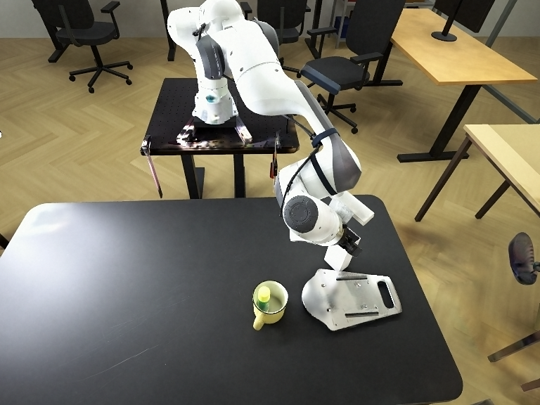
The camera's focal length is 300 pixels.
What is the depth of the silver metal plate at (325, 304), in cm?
86.3
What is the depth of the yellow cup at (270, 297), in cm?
78.4
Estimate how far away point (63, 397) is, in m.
0.701
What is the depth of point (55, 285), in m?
0.882
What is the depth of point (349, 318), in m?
0.836
